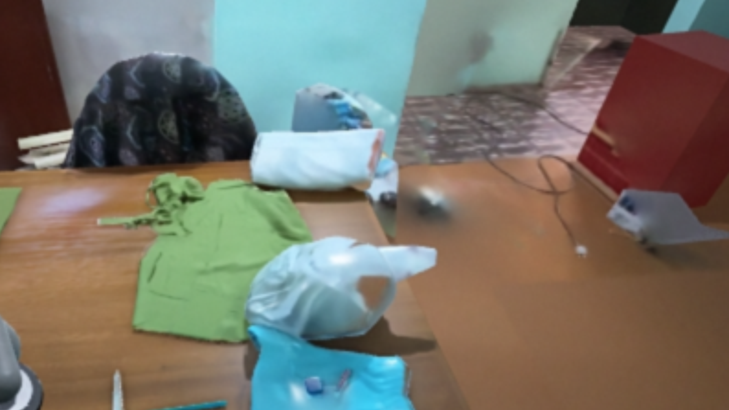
Pixel x=311, y=249 and pixel x=307, y=162: which is further from the camera?

Pixel x=307, y=162

distance from camera to the dark patterned furnishing at x=160, y=98? A rough figure will do.

43 inches

How far is it from the dark patterned furnishing at x=160, y=98 over to the white folded cloth at x=291, y=170? A rough figure will do.

15 inches

